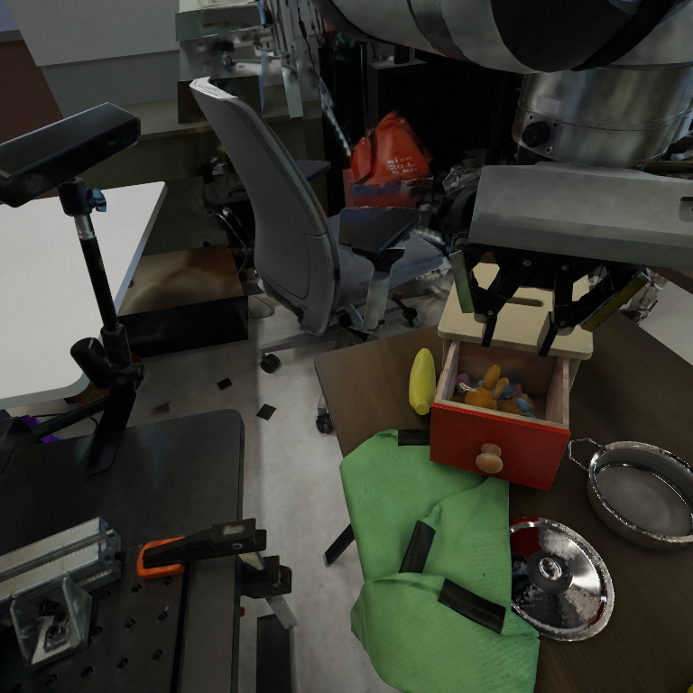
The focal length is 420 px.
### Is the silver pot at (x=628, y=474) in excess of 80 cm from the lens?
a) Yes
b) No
b

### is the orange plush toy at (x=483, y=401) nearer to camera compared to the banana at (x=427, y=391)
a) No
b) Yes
b

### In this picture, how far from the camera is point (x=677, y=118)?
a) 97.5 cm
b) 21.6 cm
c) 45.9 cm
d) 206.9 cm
b

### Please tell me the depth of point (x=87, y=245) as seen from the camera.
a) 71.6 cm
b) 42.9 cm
b

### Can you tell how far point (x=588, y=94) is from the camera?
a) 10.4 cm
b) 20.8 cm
b

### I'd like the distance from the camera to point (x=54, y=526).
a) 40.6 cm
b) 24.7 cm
a

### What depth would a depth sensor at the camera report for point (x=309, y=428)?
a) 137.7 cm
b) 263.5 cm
a

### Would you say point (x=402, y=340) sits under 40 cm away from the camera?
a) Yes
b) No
b

